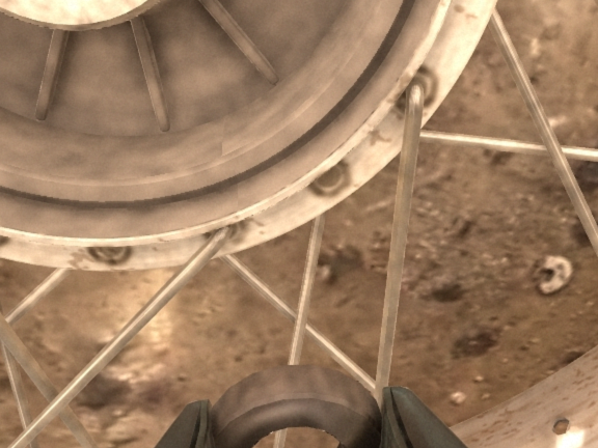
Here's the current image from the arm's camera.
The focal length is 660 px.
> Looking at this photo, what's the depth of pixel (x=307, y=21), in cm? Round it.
14 centimeters
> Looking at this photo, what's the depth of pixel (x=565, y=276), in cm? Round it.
25 centimeters
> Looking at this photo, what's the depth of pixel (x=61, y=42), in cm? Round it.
14 centimeters
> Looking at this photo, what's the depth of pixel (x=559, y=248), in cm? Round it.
24 centimeters
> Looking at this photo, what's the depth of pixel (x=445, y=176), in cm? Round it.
22 centimeters
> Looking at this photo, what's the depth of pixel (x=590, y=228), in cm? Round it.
18 centimeters
